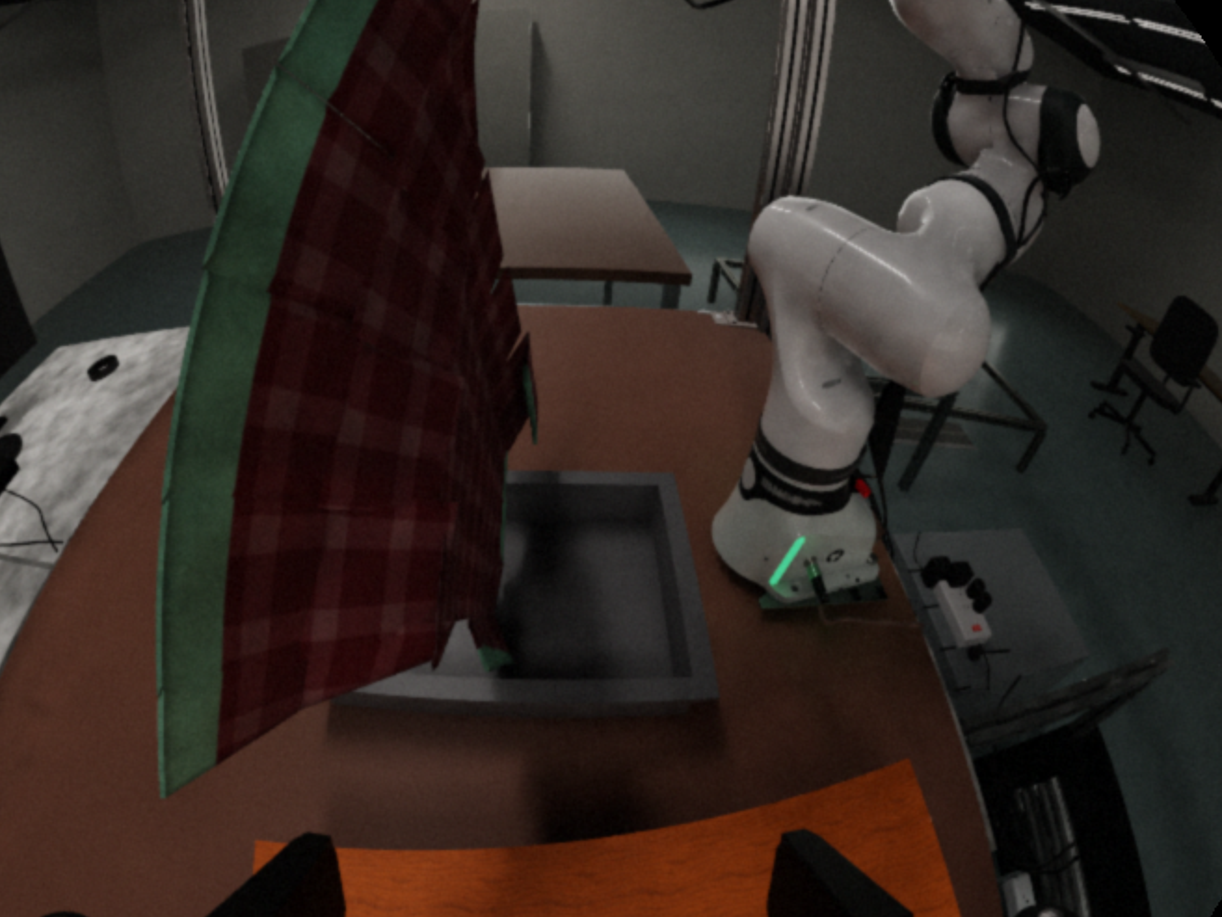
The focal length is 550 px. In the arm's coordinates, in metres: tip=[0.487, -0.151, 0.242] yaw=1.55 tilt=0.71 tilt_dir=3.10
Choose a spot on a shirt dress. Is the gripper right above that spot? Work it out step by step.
Shirt dress: at (350, 538)
Where the gripper would land: (544, 905)
Offset right in the image: about -0.085 m
Offset up in the image: about 0.129 m
Image right, in the arm's axes = (cos(yaw), sin(yaw)) = (cos(1.55), sin(1.55)) = (0.021, 1.000)
Image up, in the arm's axes = (-sin(yaw), cos(yaw)) = (-1.000, 0.021)
Move = offset right * image right + offset up * image up = -0.085 * (0.021, 1.000) + 0.129 * (-1.000, 0.021) = (-0.131, -0.082) m
Target = tip + move = (0.487, -0.151) + (-0.131, -0.082) = (0.356, -0.233) m
Distance to move = sqrt((-0.131)^2 + (-0.082)^2) = 0.155 m
Lined up (within 0.02 m)? 0.155 >= 0.02, so no
